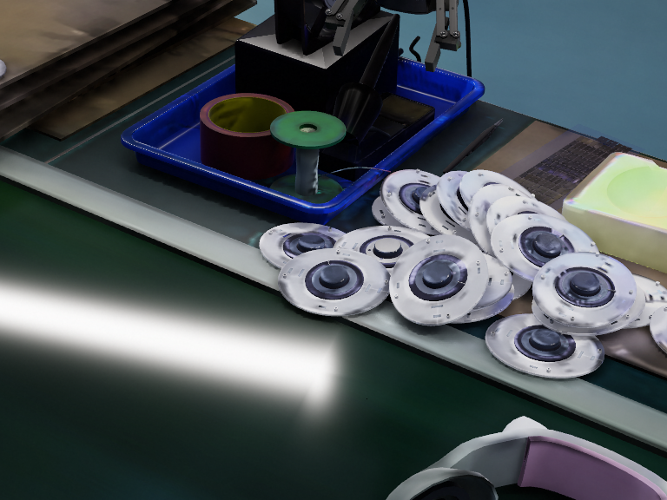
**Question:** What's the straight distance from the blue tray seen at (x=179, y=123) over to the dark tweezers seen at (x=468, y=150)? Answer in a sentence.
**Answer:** Going straight from the blue tray seen at (x=179, y=123) to the dark tweezers seen at (x=468, y=150) covers 29 cm.

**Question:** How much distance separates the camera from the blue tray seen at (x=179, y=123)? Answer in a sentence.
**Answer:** The camera is separated from the blue tray seen at (x=179, y=123) by 158 cm.

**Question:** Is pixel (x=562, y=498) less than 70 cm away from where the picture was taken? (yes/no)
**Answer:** No.

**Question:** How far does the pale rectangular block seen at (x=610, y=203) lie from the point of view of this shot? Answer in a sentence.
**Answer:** The picture puts the pale rectangular block seen at (x=610, y=203) at a depth of 141 cm.

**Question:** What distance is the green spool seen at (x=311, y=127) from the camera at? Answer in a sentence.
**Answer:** The green spool seen at (x=311, y=127) sits 145 cm from the camera.

